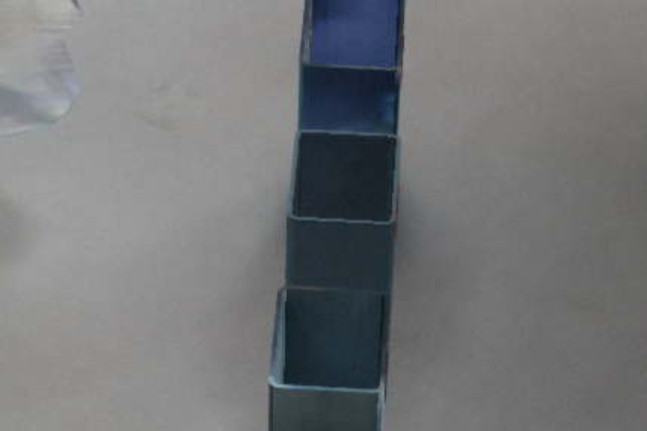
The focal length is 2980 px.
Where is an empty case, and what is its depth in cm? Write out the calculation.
Location: (314, 379)
Endpoints: (270, 367), (385, 374)
Size in the image = sqrt((385 - 270)^2 + (374 - 367)^2) = 115 px
Actual size ≈ 3.0 cm
Distance = focal length * actual size / size in the image = 2980 * 3.0 / 115 = 77.7 cm
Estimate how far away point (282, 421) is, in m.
0.78
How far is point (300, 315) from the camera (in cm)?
80.2
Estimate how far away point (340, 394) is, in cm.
76.7
